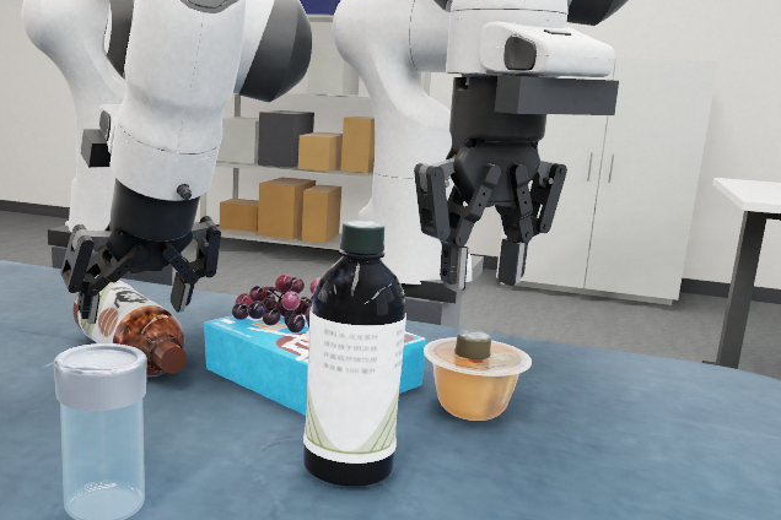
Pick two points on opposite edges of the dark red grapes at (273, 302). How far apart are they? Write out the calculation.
Real span ≈ 4.7 cm
Edges: (269, 324), (280, 276)
Span in the image = √((280 - 269)² + (324 - 276)²) = 49 px
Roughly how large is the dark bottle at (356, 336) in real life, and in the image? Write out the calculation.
Real span ≈ 16.5 cm
Edges: (348, 486), (361, 254)
Span in the image = √((361 - 348)² + (486 - 254)²) = 232 px
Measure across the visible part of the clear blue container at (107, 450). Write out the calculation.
Real span ≈ 5.0 cm
Edges: (62, 463), (143, 460)
Span in the image = √((143 - 62)² + (463 - 460)²) = 81 px
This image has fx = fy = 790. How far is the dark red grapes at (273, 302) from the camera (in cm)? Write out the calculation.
Depth = focal length × real span / span in the image = 790 × 4.7 / 49 = 75.8 cm
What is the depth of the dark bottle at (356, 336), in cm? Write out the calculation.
Depth = focal length × real span / span in the image = 790 × 16.5 / 232 = 56.2 cm
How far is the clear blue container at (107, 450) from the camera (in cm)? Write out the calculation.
Depth = focal length × real span / span in the image = 790 × 5.0 / 81 = 48.8 cm
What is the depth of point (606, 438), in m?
0.662
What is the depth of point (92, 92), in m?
1.198
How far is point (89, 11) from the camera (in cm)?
115.8
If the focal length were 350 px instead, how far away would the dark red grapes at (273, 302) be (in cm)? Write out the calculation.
Depth = focal length × real span / span in the image = 350 × 4.7 / 49 = 33.6 cm
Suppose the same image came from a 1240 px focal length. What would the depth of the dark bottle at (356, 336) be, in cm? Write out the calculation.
Depth = focal length × real span / span in the image = 1240 × 16.5 / 232 = 88.2 cm
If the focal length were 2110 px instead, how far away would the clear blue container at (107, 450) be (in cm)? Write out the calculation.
Depth = focal length × real span / span in the image = 2110 × 5.0 / 81 = 130.2 cm
